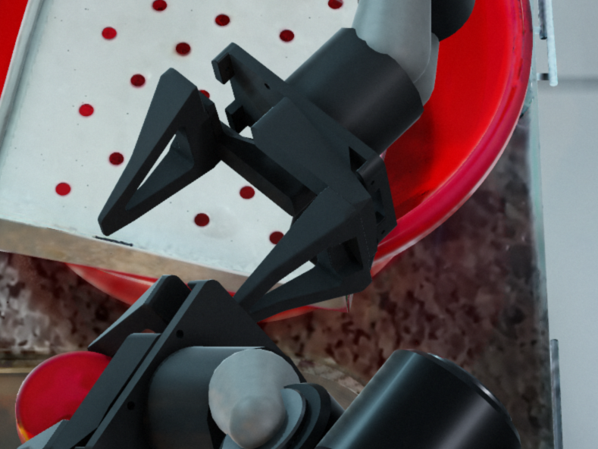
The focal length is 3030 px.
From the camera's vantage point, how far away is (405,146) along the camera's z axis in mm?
1805

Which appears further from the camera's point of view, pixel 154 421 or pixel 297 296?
pixel 297 296

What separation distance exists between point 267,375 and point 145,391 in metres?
0.083

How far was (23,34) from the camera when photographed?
5.500 ft

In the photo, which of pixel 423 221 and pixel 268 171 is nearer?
pixel 268 171

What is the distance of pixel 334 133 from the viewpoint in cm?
139.0

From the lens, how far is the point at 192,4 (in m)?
1.704

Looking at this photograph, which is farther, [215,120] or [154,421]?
[215,120]

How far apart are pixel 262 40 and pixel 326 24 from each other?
3.7 cm

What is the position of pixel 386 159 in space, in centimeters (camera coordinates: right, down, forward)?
(5.2, -3.8, 180.0)

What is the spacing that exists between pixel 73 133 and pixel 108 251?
9.7 cm

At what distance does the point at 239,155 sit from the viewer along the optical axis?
1.446 m

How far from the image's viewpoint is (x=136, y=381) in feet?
4.245

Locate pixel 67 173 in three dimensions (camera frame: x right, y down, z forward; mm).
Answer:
(-126, -28, 1644)

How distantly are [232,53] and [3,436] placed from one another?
469 mm

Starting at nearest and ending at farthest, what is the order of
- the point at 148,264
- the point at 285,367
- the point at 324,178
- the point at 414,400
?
1. the point at 414,400
2. the point at 285,367
3. the point at 324,178
4. the point at 148,264

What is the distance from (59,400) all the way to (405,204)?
0.448 metres

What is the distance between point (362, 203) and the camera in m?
1.369

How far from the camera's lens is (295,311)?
5.667ft

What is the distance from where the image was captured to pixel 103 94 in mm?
1672

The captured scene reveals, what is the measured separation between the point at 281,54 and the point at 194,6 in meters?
0.059

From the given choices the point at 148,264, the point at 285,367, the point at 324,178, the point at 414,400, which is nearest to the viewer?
the point at 414,400

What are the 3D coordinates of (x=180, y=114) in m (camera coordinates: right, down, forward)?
(-0.055, -0.051, 1.413)
